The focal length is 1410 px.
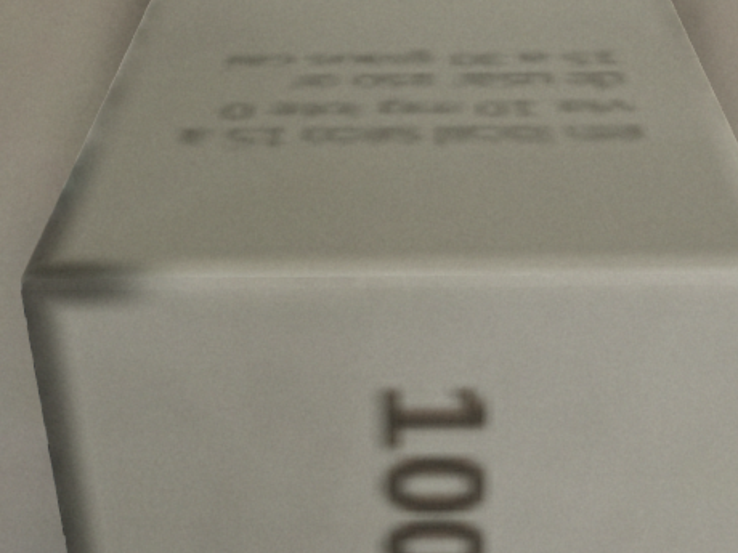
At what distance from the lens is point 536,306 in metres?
0.060

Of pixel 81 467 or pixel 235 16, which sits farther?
pixel 235 16

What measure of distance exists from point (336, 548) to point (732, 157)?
2.7cm

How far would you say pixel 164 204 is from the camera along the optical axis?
0.065 m

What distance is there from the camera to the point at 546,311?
6.0cm

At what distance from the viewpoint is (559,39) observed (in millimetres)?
82

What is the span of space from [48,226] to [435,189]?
0.018 m

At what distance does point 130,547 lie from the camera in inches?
2.65

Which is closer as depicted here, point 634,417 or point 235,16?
point 634,417

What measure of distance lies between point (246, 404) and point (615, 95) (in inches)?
1.06

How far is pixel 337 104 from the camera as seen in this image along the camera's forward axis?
7.5cm

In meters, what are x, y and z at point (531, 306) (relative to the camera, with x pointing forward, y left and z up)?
(0.060, -0.007, -0.001)

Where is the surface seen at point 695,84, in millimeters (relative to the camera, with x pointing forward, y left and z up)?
(76, -18, 10)

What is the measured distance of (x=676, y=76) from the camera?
0.253ft

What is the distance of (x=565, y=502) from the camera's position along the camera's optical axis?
65mm

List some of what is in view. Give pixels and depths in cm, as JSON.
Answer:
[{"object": "long white box", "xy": [502, 339], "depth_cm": 6.1}]
